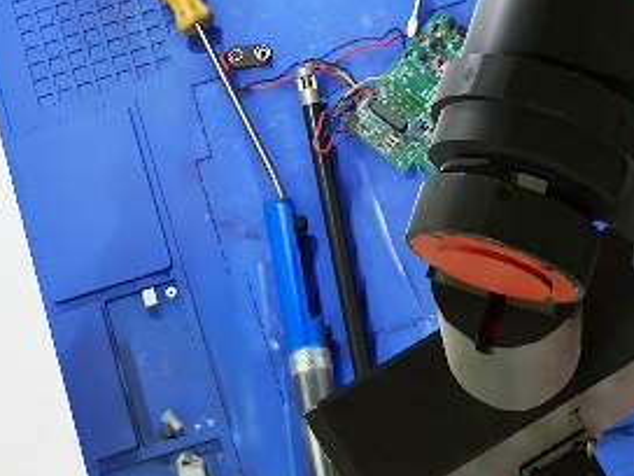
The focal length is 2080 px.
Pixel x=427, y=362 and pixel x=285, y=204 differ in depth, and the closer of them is pixel x=427, y=362.
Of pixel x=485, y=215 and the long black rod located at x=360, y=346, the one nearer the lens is pixel x=485, y=215.
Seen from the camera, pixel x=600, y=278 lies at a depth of 0.691 meters.
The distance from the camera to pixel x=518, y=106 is 0.541 meters.
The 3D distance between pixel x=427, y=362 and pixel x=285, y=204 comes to 0.284 meters.
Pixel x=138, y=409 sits 0.963 meters from the camera.
